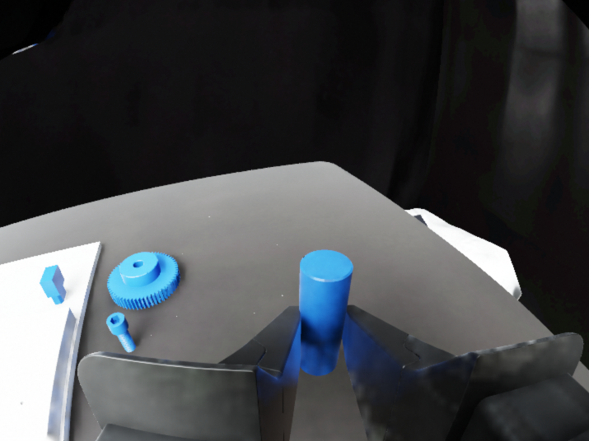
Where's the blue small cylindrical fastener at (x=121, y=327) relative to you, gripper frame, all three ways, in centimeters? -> left by 11.3 cm, down by 3.6 cm, forward by 4.5 cm
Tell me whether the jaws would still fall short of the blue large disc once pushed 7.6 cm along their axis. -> yes
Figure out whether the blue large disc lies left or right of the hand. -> left
